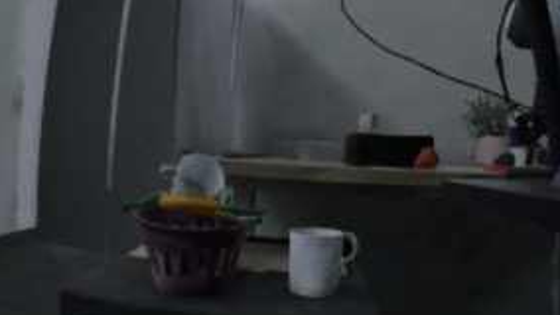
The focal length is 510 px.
the purple basket at (208, 284) z distance from camera	58.4cm.
the white mug at (310, 247) width estimate	7.3cm.
the white cup at (200, 170) or the white mug at (310, 247) farther away	The white cup.
